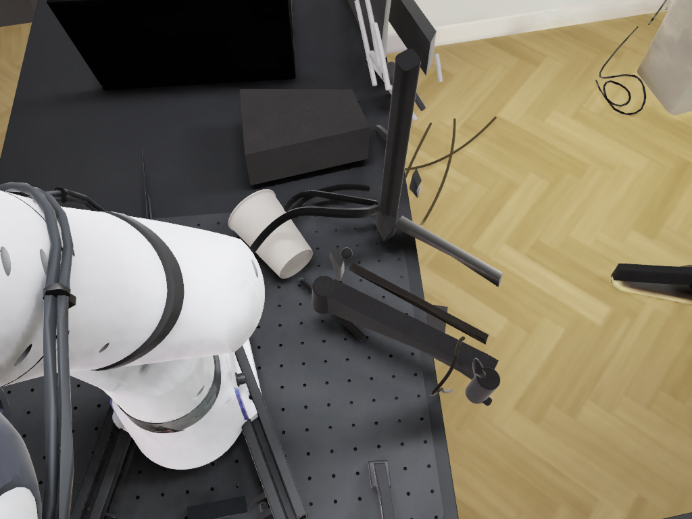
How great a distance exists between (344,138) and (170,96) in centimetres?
35.2

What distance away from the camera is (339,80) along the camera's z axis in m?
1.168

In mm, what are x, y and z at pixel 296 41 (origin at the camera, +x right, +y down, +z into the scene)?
(-92, -404, 1217)

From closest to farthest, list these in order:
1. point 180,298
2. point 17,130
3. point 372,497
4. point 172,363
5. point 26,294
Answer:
point 26,294 < point 180,298 < point 172,363 < point 372,497 < point 17,130

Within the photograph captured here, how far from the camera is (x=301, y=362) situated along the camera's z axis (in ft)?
2.938

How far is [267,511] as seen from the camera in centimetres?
77.4

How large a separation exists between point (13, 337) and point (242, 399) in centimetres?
54.2

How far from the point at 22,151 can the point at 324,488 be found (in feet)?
2.431

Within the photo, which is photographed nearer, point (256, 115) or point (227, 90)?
point (256, 115)

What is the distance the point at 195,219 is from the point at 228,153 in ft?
0.449

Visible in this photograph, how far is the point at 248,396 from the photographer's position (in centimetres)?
83.2

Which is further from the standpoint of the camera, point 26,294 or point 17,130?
point 17,130

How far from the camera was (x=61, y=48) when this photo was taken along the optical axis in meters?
1.208

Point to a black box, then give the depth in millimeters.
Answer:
(305, 146), 992 millimeters

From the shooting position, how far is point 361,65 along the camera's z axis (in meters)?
1.186

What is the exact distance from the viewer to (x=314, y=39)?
1.219 metres

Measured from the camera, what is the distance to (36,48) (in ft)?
3.964

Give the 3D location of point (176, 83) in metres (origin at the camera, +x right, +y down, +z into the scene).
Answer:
(-0.297, -0.309, 1.150)
